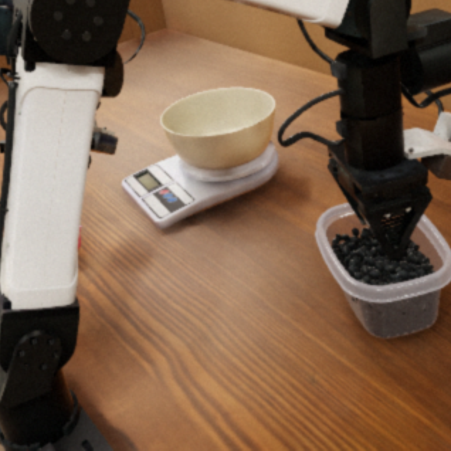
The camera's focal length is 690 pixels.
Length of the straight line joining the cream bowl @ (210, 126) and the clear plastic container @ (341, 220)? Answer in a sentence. Taking depth into account, the cream bowl @ (210, 126) and the clear plastic container @ (341, 220) are 36.1 centimeters apart.
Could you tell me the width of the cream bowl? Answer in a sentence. Measured across, the cream bowl comes to 16.3 centimeters.
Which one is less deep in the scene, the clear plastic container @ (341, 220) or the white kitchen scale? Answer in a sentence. Measured from the camera, the closer of the clear plastic container @ (341, 220) and the white kitchen scale is the clear plastic container.
